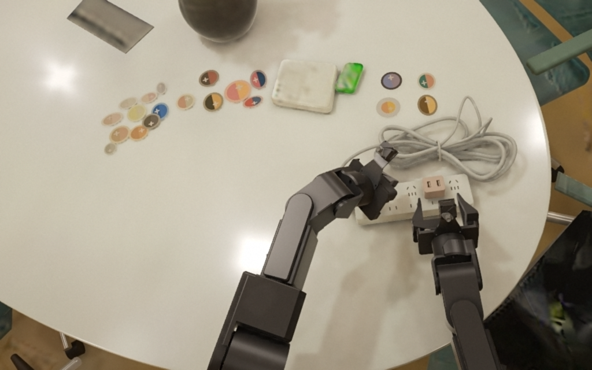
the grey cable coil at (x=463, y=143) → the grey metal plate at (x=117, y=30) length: 1.0 m
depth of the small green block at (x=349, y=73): 1.2 m
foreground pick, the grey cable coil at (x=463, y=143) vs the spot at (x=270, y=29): the grey cable coil at (x=463, y=143)
